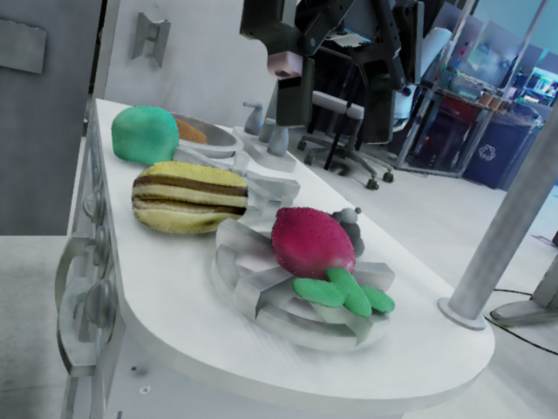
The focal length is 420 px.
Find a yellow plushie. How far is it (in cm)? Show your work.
Position in the image: (210, 202)
Endpoints: (131, 194), (247, 201)
Apparent size = √((247 - 131)² + (201 - 194)²) = 116 px
Physical size ≈ 8.7 cm
Distance = focal length · physical size / apparent size = 420 · 8.7 / 116 = 31.5 cm
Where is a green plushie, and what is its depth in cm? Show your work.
Position in the image: (156, 127)
Endpoints: (111, 130), (178, 138)
Apparent size = √((178 - 111)² + (138 - 130)²) = 67 px
Physical size ≈ 6.6 cm
Distance = focal length · physical size / apparent size = 420 · 6.6 / 67 = 41.4 cm
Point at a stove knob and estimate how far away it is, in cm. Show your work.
Position in the image: (101, 312)
Endpoints: (95, 325), (99, 281)
Apparent size = √((99 - 95)² + (325 - 281)²) = 44 px
Physical size ≈ 3.0 cm
Distance = focal length · physical size / apparent size = 420 · 3.0 / 44 = 28.6 cm
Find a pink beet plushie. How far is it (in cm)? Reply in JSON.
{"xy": [313, 255], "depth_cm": 26.9}
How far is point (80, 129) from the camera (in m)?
0.89
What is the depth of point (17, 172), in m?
0.86
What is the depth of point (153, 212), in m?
0.31
